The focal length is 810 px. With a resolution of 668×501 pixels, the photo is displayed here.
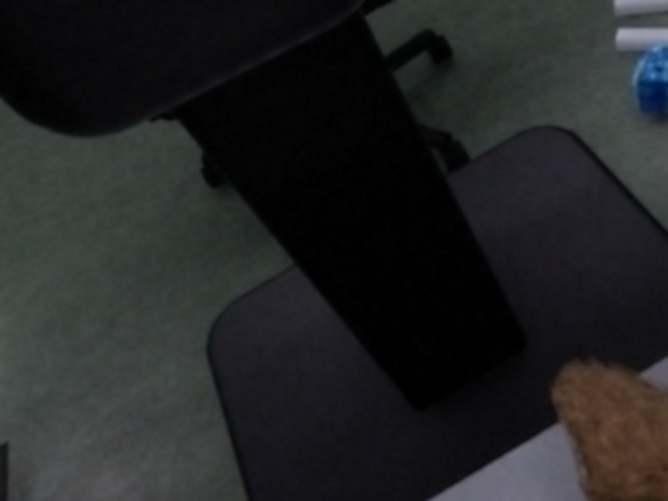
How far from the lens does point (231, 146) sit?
1.989 ft

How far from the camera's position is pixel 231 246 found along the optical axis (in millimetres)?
1708

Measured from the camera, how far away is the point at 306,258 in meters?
0.700

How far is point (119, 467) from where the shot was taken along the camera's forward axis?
4.884 ft

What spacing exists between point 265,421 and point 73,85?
698 millimetres

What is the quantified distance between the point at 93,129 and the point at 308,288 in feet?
2.392

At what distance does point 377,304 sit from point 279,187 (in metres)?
0.178

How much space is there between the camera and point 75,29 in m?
0.334

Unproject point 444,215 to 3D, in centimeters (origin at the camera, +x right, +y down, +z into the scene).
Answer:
(9.9, -3.1, 71.7)

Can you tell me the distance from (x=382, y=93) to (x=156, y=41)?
0.289 meters

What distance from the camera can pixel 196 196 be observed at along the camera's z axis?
185.3 cm

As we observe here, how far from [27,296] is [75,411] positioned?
0.377m

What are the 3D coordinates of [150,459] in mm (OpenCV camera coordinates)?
(-299, 354, 1469)

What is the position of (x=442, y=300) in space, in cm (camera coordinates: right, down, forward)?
(10.8, 4.9, 79.1)

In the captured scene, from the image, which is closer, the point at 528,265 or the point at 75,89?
the point at 75,89

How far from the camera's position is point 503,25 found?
176.8 centimetres

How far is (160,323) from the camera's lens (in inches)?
65.39

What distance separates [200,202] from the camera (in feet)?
6.021

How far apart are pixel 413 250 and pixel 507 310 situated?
16.7 cm

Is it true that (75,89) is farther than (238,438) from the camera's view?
No
